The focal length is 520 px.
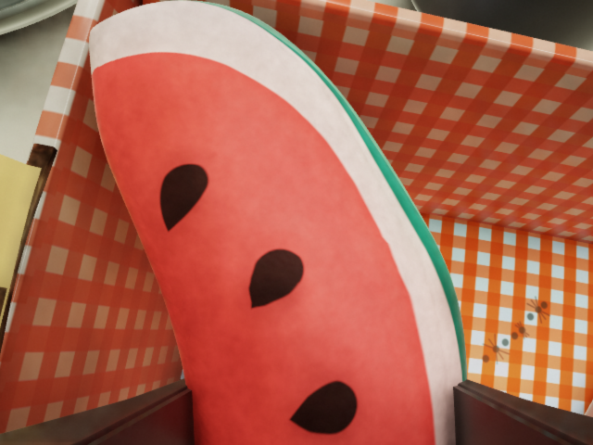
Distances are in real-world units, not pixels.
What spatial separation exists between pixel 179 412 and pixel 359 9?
0.088m

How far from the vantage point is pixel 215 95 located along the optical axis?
0.081m

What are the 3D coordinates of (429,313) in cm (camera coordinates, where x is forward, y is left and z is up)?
(8.6, -2.2, -1.5)

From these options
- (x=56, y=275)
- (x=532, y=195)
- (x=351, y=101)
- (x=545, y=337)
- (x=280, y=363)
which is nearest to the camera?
(x=280, y=363)

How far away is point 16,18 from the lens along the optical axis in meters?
0.173

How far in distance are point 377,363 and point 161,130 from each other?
5.0 centimetres

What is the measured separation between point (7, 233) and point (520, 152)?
0.437 ft

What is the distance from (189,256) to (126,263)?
0.059 m

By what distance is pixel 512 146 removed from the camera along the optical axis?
149mm

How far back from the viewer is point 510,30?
0.188 metres

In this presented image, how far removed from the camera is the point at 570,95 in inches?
4.93

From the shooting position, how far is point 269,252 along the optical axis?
0.081 m

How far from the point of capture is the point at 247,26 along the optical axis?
0.278ft

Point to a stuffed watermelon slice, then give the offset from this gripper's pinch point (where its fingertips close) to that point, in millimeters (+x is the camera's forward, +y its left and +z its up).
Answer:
(317, 311), offset (-32, 2, 22)

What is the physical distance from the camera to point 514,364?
0.639ft

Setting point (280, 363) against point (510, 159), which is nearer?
point (280, 363)

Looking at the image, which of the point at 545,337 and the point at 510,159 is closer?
the point at 510,159

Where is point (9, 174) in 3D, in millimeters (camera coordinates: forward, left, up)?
(98, 53, 9)
